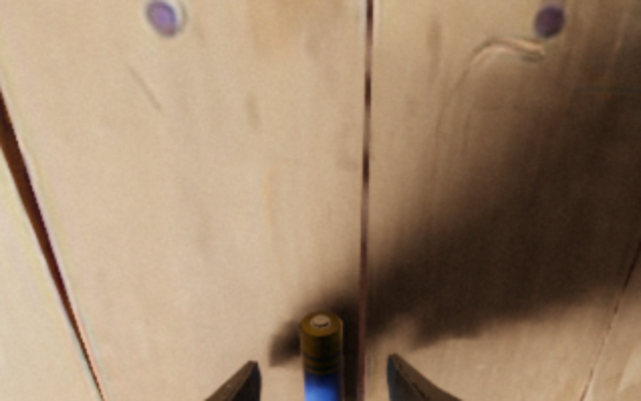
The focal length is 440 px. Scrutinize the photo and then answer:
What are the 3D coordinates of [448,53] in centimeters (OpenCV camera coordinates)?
(3.3, -3.6, 11.9)

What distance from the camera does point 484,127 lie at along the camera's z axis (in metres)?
0.126

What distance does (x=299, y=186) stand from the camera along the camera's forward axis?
129mm

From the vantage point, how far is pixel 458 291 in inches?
5.76

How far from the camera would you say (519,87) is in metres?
0.123

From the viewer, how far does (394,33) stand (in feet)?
0.381

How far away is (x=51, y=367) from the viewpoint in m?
0.145

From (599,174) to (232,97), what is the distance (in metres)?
0.110

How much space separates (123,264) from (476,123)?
0.364 feet

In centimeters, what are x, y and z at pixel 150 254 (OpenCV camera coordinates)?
(-5.1, 1.8, 13.3)

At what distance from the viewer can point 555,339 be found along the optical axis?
15.8cm

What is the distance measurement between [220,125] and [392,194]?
0.052 meters

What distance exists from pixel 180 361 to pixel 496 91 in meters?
0.131

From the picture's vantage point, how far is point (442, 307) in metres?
0.148

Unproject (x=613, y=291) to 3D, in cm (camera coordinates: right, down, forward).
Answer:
(10.6, 3.3, 15.1)

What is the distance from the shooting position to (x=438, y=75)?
12.1 cm

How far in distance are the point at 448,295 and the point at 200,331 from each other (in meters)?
0.085

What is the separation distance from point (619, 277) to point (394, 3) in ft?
0.393
